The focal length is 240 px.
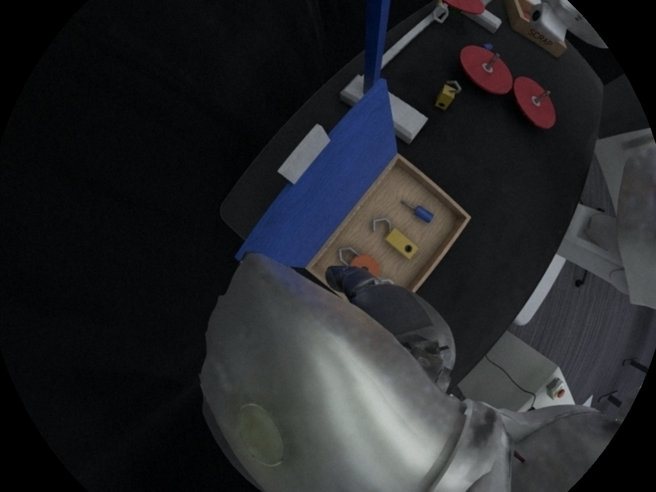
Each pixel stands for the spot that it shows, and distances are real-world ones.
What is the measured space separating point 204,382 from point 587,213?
0.863 m

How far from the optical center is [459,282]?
376mm

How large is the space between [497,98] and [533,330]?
146.3 centimetres

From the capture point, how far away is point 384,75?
368mm

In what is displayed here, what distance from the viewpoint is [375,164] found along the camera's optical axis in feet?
0.964

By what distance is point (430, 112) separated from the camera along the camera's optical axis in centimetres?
36.4

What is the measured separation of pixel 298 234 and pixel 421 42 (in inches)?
19.65

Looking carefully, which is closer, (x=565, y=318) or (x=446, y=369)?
(x=446, y=369)

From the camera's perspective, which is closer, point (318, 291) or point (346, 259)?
point (318, 291)

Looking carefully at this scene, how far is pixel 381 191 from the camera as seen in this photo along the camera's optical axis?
357 mm

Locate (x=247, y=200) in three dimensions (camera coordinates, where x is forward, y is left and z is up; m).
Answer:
(0.408, 0.146, 0.083)

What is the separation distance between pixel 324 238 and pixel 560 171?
1.825ft

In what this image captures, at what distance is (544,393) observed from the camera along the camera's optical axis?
0.569 meters

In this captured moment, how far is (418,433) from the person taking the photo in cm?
3.8

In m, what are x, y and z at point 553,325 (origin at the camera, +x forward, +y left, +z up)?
(1.019, -1.525, -0.540)

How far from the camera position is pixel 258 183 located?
1.325 feet

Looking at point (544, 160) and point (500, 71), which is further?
point (544, 160)
